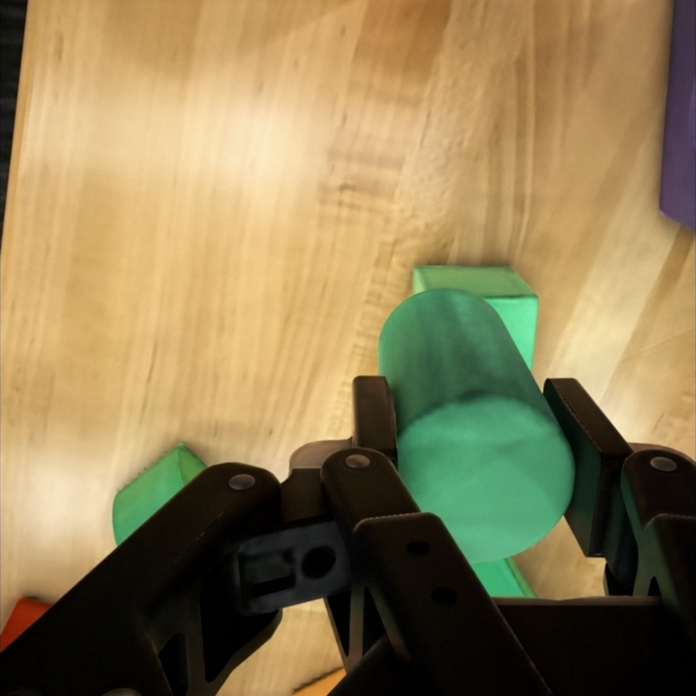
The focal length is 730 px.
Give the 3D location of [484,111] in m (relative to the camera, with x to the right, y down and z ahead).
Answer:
(0.047, -0.081, 0.250)

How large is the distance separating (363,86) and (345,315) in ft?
0.267

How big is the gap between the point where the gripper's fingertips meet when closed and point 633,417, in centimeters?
16.1

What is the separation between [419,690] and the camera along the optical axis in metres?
0.073

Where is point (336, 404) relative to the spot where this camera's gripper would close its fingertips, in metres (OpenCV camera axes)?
(-0.030, 0.008, 0.123)

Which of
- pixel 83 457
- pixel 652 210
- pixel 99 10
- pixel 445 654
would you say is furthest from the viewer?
pixel 83 457

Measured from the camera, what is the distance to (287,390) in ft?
0.938

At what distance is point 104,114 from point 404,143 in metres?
0.101

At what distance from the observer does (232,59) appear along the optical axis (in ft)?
0.787

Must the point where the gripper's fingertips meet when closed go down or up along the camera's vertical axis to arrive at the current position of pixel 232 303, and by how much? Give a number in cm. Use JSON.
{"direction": "up", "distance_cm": 3.1}

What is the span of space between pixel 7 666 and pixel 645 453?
0.322ft

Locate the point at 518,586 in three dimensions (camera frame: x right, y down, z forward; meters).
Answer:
(0.069, 0.096, 0.295)

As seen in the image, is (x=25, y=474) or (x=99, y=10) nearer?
(x=99, y=10)

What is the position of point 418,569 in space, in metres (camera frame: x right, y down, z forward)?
(0.008, 0.026, 0.086)

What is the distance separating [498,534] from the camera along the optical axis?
146 mm

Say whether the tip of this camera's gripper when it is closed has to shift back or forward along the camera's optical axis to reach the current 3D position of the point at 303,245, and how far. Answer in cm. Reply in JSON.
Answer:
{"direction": "forward", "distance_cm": 9.8}

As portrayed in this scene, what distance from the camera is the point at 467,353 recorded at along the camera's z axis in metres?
0.156

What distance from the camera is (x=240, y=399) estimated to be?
28.6 centimetres

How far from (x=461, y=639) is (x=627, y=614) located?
2.7 cm

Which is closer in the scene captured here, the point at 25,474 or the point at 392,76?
the point at 392,76

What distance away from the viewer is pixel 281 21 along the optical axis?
0.236 metres

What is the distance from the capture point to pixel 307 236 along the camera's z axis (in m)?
0.263

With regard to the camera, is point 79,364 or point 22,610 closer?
point 79,364

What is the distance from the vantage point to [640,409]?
0.297 m

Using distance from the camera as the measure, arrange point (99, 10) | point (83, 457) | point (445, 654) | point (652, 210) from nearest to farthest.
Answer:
point (445, 654) → point (99, 10) → point (652, 210) → point (83, 457)

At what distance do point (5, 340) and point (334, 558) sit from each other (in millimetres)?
203
